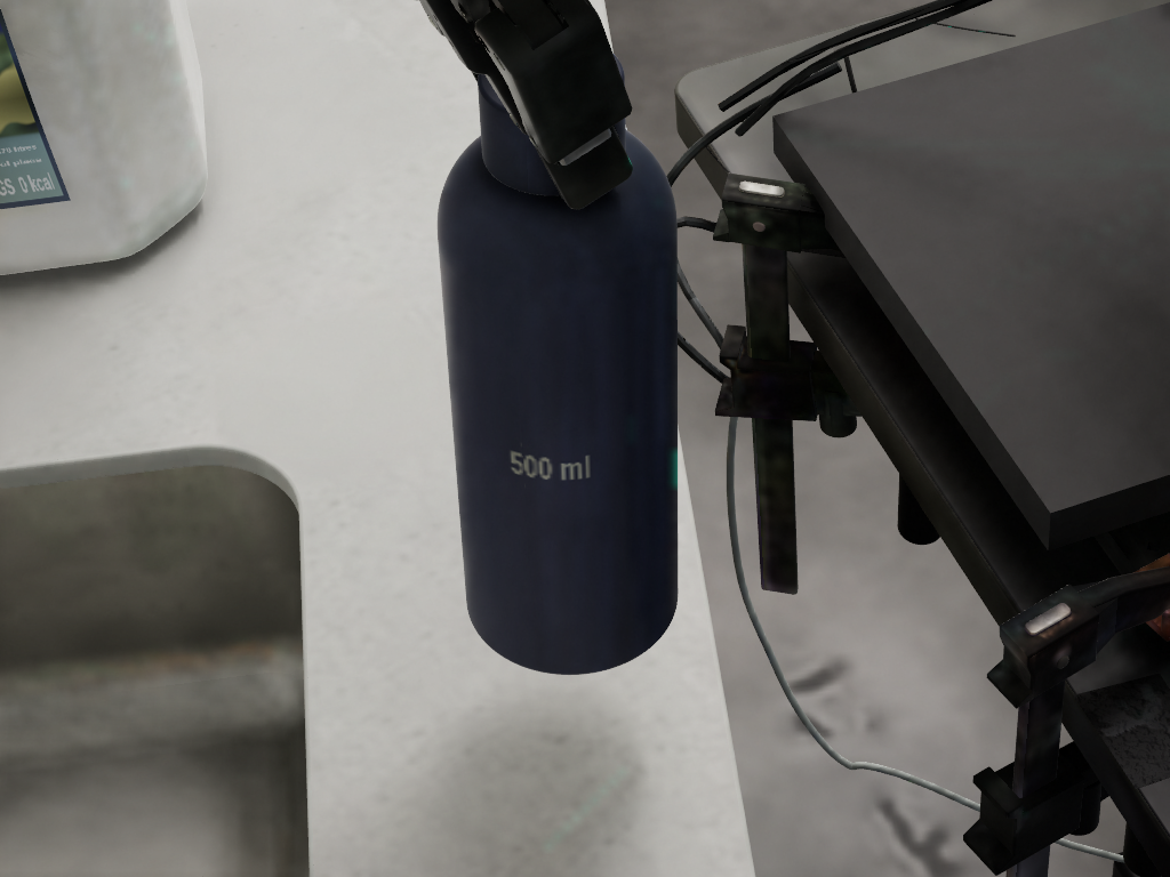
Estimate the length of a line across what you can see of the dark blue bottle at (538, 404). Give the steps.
True size ≈ 7.1 cm
Edge pixels: (451, 408), (677, 399)
Size in pixels = √((677 − 451)² + (408 − 399)²) = 226 px
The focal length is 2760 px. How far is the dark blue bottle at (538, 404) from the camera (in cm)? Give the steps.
Depth = focal length × true size ÷ size in pixels = 2760 × 7.1 ÷ 226 = 86.7 cm
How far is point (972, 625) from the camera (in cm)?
216.6
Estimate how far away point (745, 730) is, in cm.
210.7
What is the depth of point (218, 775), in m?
1.171
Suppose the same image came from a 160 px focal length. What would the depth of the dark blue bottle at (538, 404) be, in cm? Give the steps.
Depth = focal length × true size ÷ size in pixels = 160 × 7.1 ÷ 226 = 5.0 cm
